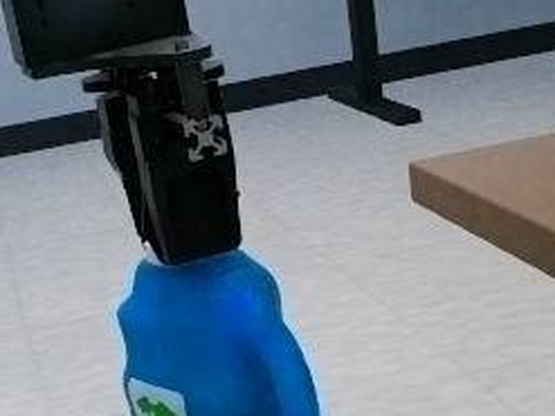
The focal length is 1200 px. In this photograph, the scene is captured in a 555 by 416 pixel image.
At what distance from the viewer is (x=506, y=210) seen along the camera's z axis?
1.583 feet

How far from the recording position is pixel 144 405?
1.196ft

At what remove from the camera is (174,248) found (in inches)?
13.32

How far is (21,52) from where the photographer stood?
12.84 inches

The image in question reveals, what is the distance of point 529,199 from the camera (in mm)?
490
